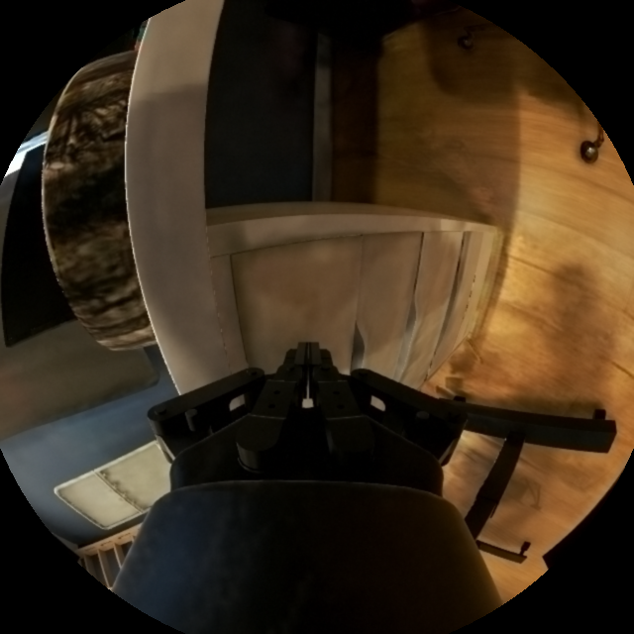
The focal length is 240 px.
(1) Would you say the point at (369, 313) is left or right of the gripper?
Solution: right
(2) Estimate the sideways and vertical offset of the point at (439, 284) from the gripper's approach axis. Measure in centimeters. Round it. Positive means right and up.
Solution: 19, 3
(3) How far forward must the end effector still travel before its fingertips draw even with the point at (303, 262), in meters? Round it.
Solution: 0.01
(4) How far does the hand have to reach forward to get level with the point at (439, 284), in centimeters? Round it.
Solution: 17
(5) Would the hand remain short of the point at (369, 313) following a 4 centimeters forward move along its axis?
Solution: Yes
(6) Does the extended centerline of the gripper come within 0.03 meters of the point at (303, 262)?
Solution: No
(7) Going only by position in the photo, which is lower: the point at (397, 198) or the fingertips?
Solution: The fingertips
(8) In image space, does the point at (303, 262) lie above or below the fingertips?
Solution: Above
